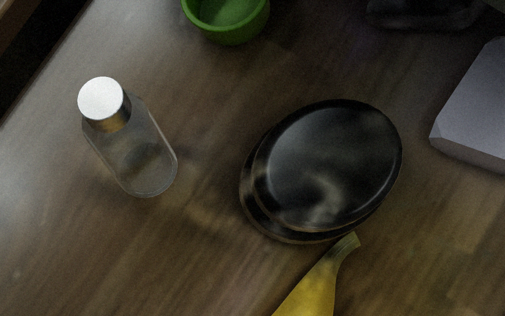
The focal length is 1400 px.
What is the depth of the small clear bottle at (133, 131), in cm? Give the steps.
Real size ~ 3.3 cm
Endpoints: (96, 154), (154, 119)
Apparent size = sqrt((154 - 96)**2 + (154 - 119)**2) = 68 px
Distance = focal length * real size / apparent size = 1400 * 3.3 / 68 = 67.9 cm
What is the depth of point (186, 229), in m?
0.73
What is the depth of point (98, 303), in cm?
72.2
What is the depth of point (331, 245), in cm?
71.2
